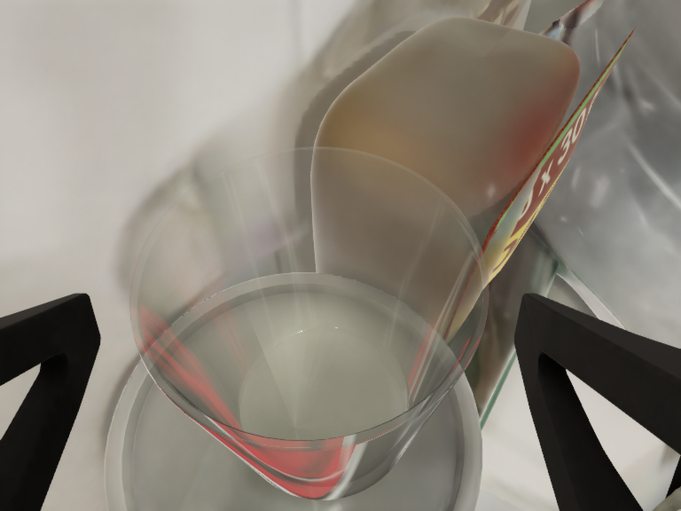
Let me know the depth of the clear cup near 276,314. (in cm) 17 cm.
Pick the nearer of pixel 642,2 and pixel 622,48. Pixel 622,48.
How far away does pixel 679,188 sit from the point where this was shot (cm)? 26 cm.
Tell me how far into the scene pixel 580,377 sits, measured from the camera. (in cm) 9 cm.
Order pixel 667,299 and pixel 471,491 by distance to the camera: which is closest? Pixel 471,491.
